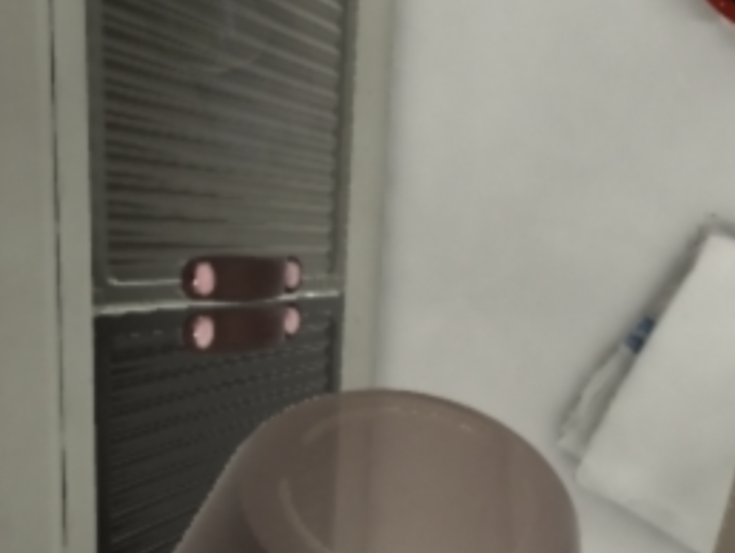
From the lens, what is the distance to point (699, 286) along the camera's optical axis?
0.483 metres

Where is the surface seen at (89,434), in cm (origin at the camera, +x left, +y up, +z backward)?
(10.7, -6.5, -37.6)

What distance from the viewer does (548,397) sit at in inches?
21.58

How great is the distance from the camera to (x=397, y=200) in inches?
23.28

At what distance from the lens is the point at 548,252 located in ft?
1.794

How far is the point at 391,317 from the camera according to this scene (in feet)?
1.955

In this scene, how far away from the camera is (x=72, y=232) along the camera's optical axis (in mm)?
365

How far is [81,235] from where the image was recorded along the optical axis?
36.9 cm

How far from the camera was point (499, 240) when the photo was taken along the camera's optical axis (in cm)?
56.1

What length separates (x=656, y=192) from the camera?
51.6 cm
